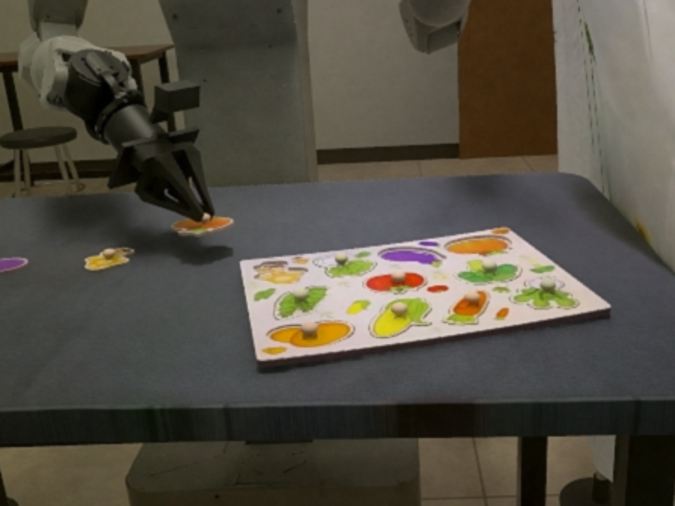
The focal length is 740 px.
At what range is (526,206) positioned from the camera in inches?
36.22

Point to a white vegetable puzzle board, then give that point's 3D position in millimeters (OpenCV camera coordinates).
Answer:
(434, 266), at (97, 14, 741)

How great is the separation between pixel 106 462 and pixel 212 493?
0.614 meters

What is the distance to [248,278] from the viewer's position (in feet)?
2.380

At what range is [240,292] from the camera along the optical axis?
0.723 meters

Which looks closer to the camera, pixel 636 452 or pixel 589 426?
pixel 589 426

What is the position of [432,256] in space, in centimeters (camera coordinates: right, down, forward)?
(9.9, 0.3, 76.9)

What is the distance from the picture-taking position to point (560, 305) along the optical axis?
0.624 meters

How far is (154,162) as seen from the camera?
79.4 cm

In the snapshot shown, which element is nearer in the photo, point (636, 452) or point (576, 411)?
point (576, 411)

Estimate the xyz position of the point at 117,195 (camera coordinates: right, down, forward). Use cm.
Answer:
(-32.0, -8.4, 109.3)

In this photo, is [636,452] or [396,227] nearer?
[636,452]

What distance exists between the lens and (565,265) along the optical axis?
731 millimetres

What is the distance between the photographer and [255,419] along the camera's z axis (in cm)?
53.2

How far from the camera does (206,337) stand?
636 millimetres

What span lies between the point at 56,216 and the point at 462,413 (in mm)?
695

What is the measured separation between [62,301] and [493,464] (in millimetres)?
1167

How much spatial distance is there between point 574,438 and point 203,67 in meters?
1.186
